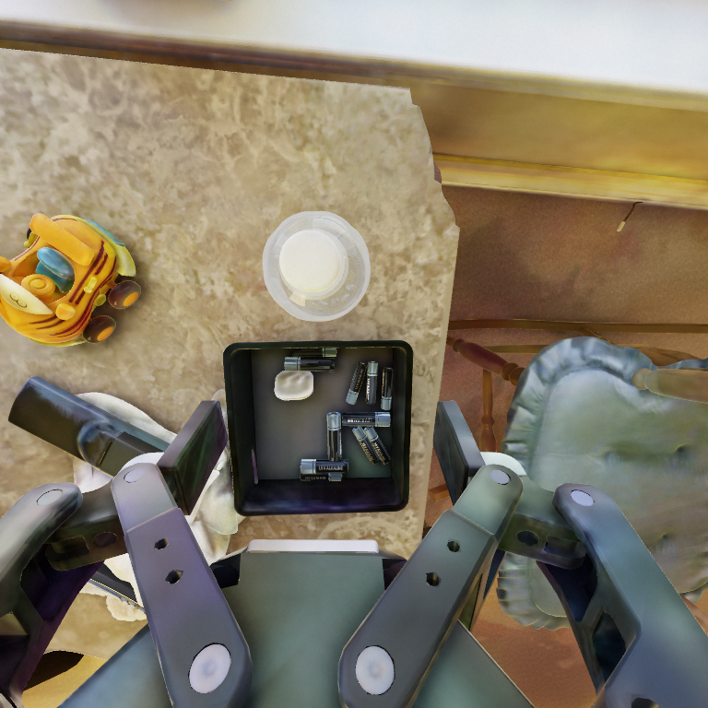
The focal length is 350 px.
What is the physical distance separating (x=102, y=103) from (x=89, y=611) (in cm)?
54.4

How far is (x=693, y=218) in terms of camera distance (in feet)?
3.00

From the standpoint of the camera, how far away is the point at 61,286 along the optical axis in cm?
30.0

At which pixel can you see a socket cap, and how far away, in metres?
(301, 380), 0.347 metres

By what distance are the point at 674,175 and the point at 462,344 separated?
0.57 metres

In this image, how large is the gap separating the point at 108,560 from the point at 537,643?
4.538 feet

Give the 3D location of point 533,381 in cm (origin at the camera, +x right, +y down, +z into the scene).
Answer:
(25.5, 3.9, 49.5)

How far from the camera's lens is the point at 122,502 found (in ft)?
0.28

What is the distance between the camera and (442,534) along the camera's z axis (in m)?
0.07

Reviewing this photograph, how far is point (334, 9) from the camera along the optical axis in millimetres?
345

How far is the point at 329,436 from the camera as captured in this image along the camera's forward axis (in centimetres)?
35.8

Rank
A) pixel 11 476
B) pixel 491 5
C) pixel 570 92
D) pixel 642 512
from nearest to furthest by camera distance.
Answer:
pixel 491 5 → pixel 11 476 → pixel 570 92 → pixel 642 512

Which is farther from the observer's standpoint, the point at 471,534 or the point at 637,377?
the point at 637,377

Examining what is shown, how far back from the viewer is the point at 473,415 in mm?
990

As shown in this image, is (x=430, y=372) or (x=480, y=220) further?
(x=480, y=220)

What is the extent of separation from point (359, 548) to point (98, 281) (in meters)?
0.34

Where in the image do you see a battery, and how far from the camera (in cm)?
(369, 418), 35.5 cm

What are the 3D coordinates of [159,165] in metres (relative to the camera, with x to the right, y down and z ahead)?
(-0.183, -0.177, 0.327)

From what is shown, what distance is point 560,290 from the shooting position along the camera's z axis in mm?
936
